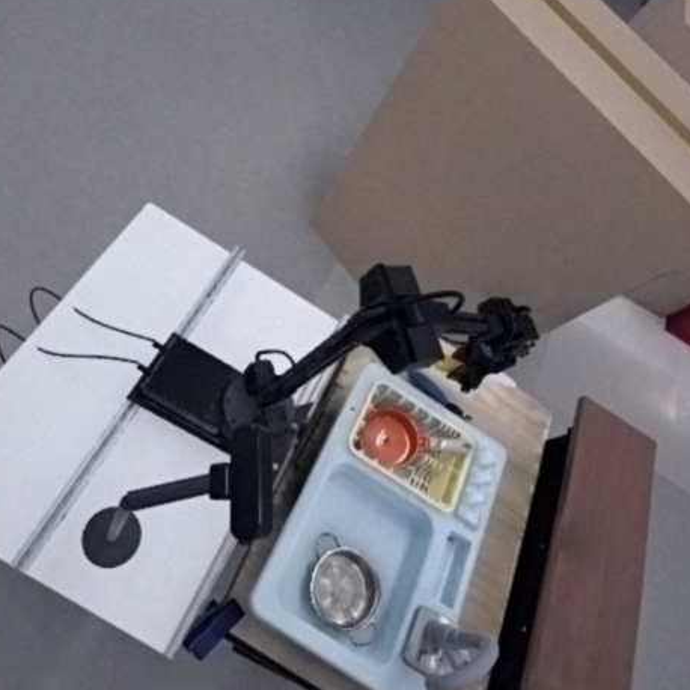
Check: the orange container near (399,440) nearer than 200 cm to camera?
Yes

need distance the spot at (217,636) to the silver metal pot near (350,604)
Roughly 18.7 cm

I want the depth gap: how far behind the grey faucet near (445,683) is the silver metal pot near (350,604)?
Roughly 17.1 cm

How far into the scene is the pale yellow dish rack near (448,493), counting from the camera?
Roughly 87.7 cm

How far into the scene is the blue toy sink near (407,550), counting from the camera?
Roughly 87.2 cm

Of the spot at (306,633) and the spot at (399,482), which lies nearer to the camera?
The spot at (306,633)

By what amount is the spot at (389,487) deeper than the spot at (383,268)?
Roughly 28.3 cm

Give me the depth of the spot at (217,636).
Roughly 72.8 cm

